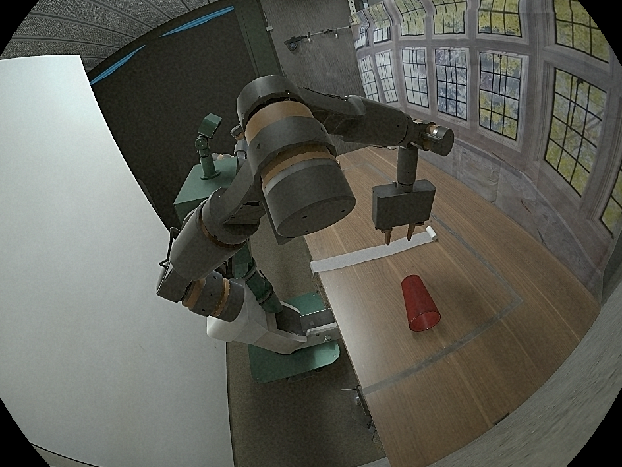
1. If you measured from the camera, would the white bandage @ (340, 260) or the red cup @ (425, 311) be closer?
The red cup.
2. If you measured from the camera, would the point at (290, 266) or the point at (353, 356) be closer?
The point at (353, 356).
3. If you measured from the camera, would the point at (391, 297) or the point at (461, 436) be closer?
The point at (461, 436).
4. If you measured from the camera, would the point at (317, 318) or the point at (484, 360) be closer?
The point at (484, 360).
